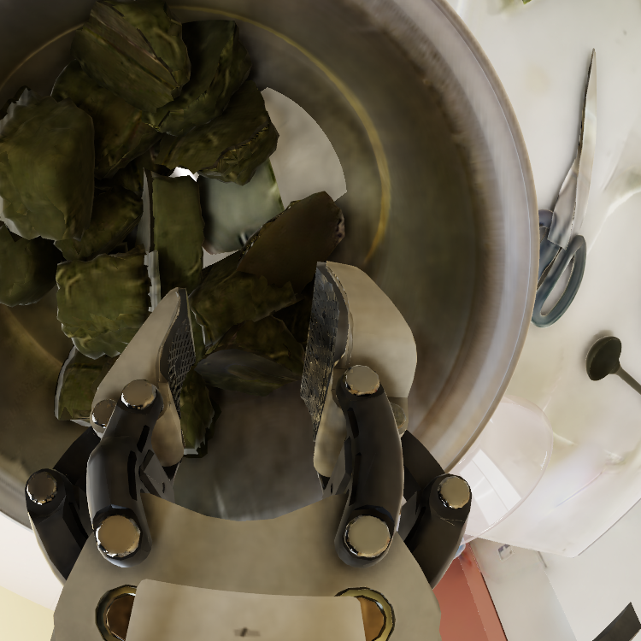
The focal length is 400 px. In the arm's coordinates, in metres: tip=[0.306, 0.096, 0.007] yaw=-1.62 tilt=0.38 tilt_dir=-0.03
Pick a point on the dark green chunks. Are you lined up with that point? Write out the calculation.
Dark green chunks: at (138, 55)
Where the gripper would land: (253, 252)
Gap right in the picture ≈ -0.040 m
Gap up in the picture ≈ 0.084 m
Picture right, in the arm's axes = (cos(yaw), sin(yaw)) = (cos(-1.62), sin(-1.62)) = (-0.049, -0.999)
Picture up, in the arm's axes = (-sin(yaw), cos(yaw)) = (0.999, -0.049)
Move = gap right · picture right + gap up · picture up = -0.040 · (-0.049, -0.999) + 0.084 · (0.999, -0.049) = (0.086, 0.036) m
New position = tip + move = (0.306, 0.096) + (0.086, 0.036) = (0.392, 0.132) m
Distance to move = √(0.086² + 0.036²) = 0.093 m
Lined up (within 0.02 m)? 0.093 ≥ 0.02, so no
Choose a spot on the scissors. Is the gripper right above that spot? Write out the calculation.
Scissors: at (582, 164)
Where the gripper would land: (253, 252)
Gap right in the picture ≈ 0.208 m
Gap up in the picture ≈ 0.058 m
Picture right, in the arm's axes = (cos(yaw), sin(yaw)) = (cos(-1.62), sin(-1.62)) = (-0.049, -0.999)
Picture up, in the arm's axes = (-sin(yaw), cos(yaw)) = (0.999, -0.049)
Move = gap right · picture right + gap up · picture up = 0.208 · (-0.049, -0.999) + 0.058 · (0.999, -0.049) = (0.048, -0.211) m
New position = tip + move = (0.306, 0.096) + (0.048, -0.211) = (0.354, -0.115) m
Distance to move = √(0.048² + (-0.211)²) = 0.216 m
Lined up (within 0.02 m)? 0.216 ≥ 0.02, so no
